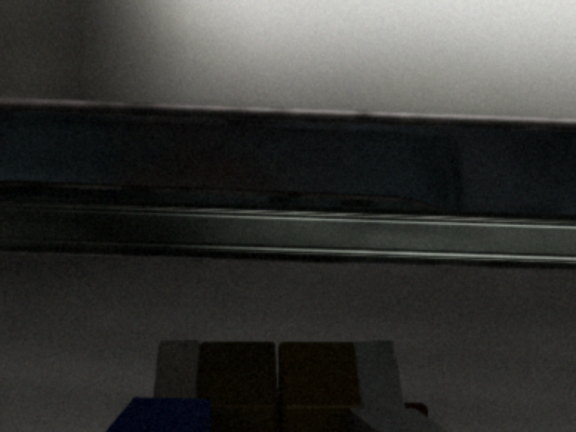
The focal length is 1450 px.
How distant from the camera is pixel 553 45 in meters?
0.162

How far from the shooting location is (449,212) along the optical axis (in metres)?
0.166

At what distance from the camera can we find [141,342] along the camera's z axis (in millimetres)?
376

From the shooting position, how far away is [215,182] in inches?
10.92

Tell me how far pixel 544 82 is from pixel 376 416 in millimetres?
42

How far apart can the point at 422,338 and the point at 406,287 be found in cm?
1.4

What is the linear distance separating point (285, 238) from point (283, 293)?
21.4cm

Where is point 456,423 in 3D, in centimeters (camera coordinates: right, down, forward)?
(4.4, 5.4, 37.8)

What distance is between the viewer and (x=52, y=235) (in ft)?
0.536

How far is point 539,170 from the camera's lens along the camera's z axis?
288mm

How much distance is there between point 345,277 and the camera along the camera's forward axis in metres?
0.378

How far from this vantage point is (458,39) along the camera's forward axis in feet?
0.529

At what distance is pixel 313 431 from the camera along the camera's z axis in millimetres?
167

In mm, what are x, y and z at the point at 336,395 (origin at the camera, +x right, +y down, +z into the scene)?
(6, 21, 167)

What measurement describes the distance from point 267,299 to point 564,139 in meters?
0.113

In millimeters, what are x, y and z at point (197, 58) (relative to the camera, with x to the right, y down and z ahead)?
(-10, -17, 161)
